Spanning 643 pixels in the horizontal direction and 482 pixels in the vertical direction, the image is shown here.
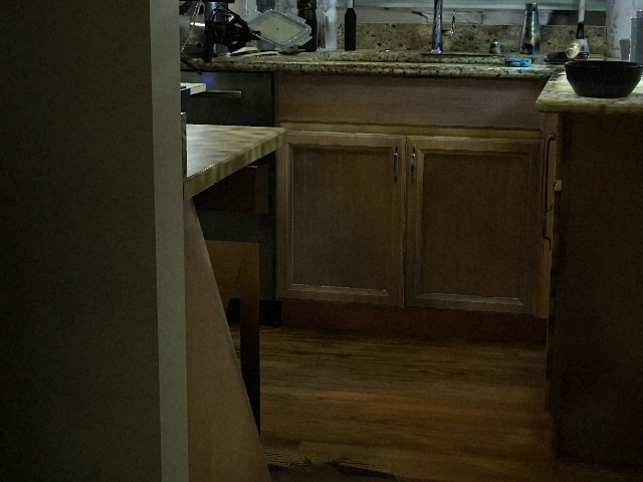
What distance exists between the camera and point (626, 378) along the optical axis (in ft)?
10.250

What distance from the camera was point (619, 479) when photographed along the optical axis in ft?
10.080

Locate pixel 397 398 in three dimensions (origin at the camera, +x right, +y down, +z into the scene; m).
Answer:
(0.219, 0.453, 3.630)

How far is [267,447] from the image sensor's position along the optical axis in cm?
326.3

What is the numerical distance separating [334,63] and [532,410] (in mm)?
1257

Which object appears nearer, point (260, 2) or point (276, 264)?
point (276, 264)

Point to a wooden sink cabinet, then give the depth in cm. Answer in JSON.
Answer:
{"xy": [461, 263], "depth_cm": 406.1}

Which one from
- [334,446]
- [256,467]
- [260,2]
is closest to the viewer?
[256,467]

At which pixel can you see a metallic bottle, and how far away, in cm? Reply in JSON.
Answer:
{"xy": [531, 48], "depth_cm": 436.4}

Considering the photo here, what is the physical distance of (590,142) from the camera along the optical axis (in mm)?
3020

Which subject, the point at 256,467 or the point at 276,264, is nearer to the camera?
the point at 256,467

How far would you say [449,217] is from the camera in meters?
4.036

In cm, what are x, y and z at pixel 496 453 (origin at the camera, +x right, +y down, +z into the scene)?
(44.9, 54.5, 323.0)

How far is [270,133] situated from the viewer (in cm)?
242.2

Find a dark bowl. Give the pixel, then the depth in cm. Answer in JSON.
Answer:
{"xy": [617, 81], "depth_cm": 299.9}

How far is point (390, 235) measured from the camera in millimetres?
4084

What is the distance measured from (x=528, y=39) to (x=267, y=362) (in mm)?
1454

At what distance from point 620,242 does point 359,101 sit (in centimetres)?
121.7

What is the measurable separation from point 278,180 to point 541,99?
131.2cm

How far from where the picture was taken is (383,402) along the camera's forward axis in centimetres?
359.7

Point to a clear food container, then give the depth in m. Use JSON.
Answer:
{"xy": [290, 23], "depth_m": 4.099}
